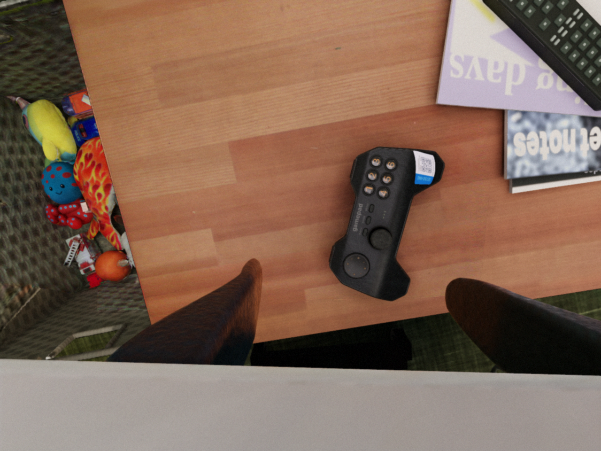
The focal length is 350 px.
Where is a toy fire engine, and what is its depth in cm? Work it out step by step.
Pixel: (78, 245)
Opposite edges: (72, 236), (88, 272)
Span in the image = √((88 - 72)² + (272 - 236)²) = 39 px
Actual span ≈ 9.1 cm
Depth = focal length · actual span / span in the image = 350 · 9.1 / 39 = 81.7 cm
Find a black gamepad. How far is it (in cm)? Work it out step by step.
Pixel: (390, 196)
Opposite edges: (360, 292), (403, 147)
Span in the image = √((403 - 360)² + (292 - 147)²) = 151 px
Actual span ≈ 14.5 cm
Depth = focal length · actual span / span in the image = 350 · 14.5 / 151 = 33.6 cm
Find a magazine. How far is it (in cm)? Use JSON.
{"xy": [466, 69], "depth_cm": 33.3}
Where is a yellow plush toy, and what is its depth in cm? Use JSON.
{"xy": [45, 125], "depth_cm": 72.5}
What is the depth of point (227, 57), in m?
0.35
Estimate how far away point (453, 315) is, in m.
0.15
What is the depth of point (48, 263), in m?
0.76
